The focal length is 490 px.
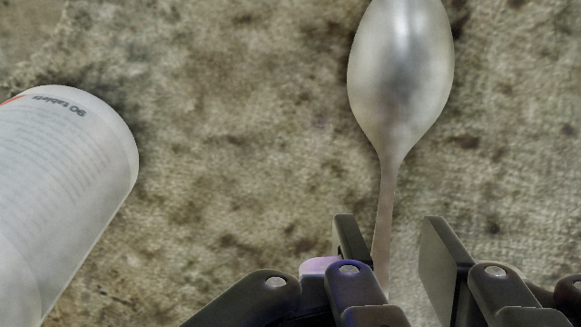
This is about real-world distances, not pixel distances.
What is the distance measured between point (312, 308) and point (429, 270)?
56mm

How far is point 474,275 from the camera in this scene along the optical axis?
118 mm

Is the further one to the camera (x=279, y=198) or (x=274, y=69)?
(x=279, y=198)

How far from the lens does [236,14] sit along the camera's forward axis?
15.6 cm

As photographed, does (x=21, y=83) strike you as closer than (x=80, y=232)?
No

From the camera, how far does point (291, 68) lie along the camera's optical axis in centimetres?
16.3

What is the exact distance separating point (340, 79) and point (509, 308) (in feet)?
0.300

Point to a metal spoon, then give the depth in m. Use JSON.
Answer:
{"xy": [398, 86], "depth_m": 0.151}

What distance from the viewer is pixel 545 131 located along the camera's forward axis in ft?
0.554

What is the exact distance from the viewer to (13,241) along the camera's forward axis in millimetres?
106

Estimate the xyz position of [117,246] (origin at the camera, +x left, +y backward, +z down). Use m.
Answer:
(0.069, -0.197, 0.033)

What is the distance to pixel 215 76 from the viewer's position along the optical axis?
165 millimetres

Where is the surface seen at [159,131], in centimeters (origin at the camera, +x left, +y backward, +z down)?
(4.6, -17.4, -1.1)

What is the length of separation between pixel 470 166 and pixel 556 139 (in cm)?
3.0

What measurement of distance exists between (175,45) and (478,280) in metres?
0.114

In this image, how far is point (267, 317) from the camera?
10.4cm

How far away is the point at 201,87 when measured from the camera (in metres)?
0.167

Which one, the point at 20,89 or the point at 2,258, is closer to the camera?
the point at 2,258
